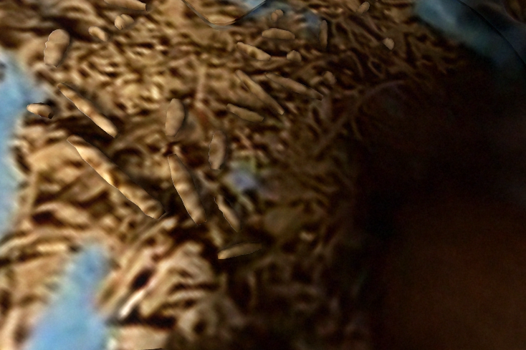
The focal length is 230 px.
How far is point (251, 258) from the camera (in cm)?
10.0
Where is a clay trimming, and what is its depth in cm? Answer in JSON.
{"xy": [122, 179], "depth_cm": 9.2}
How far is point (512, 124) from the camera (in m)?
0.14
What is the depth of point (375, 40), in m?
0.15
